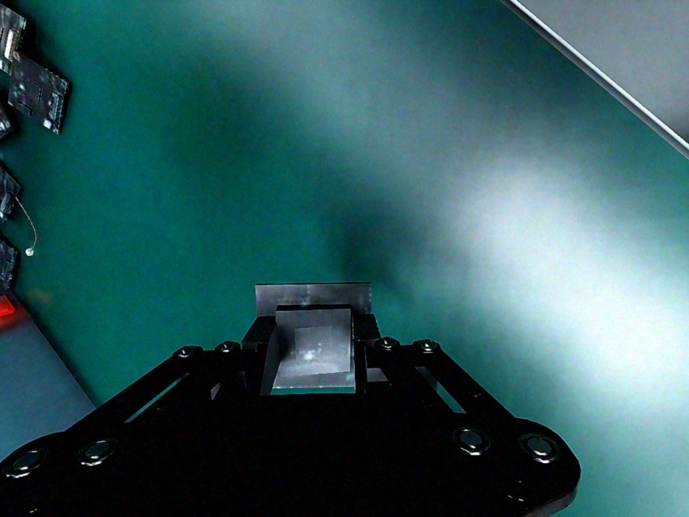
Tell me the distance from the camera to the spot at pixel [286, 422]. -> Approximately 0.070m.
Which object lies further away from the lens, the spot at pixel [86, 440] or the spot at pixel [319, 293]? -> The spot at pixel [319, 293].
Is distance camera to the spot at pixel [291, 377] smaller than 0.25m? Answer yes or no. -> Yes.
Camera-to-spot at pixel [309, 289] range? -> Approximately 0.130m.
